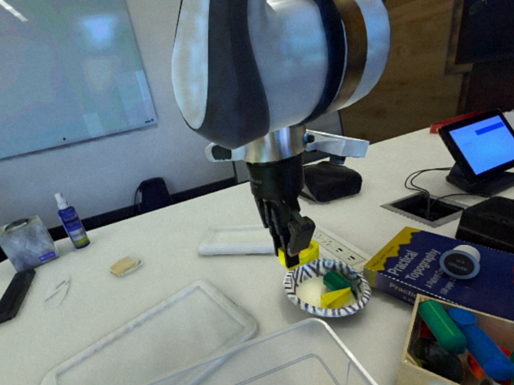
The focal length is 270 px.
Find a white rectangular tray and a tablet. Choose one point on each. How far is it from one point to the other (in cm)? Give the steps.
White rectangular tray: pixel (251, 240), depth: about 70.5 cm
Tablet: pixel (475, 164), depth: about 71.9 cm
Offset across the image: about 64.3 cm
Depth offset = 71.9 - 70.5 = 1.4 cm
Total distance = sqrt(offset across the image^2 + depth offset^2) = sqrt(64.3^2 + 1.4^2) = 64.3 cm
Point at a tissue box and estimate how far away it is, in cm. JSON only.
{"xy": [19, 243], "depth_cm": 77.3}
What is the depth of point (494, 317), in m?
0.352
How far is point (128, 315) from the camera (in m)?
0.562
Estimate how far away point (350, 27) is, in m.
0.184
